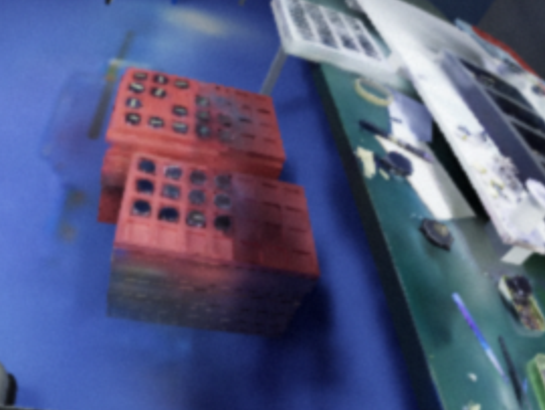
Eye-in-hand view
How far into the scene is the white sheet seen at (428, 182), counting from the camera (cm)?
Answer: It's about 71.9 cm away.
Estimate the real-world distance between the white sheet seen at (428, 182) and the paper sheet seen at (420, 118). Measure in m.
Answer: Looks like 0.238 m.
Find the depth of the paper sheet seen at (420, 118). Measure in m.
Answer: It's 0.905 m away.
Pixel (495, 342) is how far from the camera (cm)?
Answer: About 50.6 cm.
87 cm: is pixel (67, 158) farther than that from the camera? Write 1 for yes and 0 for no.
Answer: 1
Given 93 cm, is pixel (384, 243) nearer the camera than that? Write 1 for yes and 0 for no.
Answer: 1
